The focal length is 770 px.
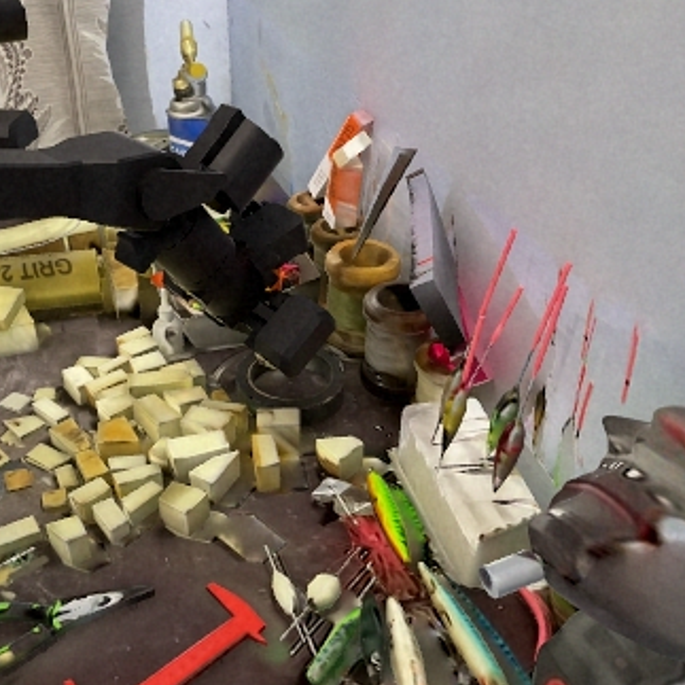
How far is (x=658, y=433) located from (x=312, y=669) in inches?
11.05

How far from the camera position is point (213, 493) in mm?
646

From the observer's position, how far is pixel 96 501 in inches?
24.92

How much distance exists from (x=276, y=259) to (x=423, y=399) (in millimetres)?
198

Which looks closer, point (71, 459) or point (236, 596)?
point (236, 596)

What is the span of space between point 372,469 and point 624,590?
332 millimetres

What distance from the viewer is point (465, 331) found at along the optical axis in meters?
0.652

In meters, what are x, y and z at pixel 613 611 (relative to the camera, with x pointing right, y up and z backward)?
(0.126, -0.125, -0.361)

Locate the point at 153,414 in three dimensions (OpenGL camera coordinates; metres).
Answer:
(-0.174, -0.066, -0.701)

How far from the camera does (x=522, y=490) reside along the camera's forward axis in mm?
593

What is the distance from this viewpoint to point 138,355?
794 mm

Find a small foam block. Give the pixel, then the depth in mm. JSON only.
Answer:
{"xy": [191, 425], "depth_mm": 695}

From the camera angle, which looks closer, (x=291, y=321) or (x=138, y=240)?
(x=138, y=240)

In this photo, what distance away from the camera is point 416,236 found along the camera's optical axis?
2.041 feet

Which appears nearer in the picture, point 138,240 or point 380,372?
point 138,240

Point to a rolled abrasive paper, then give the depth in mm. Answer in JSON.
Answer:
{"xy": [75, 268], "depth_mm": 869}

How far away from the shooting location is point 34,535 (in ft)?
2.000

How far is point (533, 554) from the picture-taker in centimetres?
36.2

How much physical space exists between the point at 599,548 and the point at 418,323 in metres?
0.384
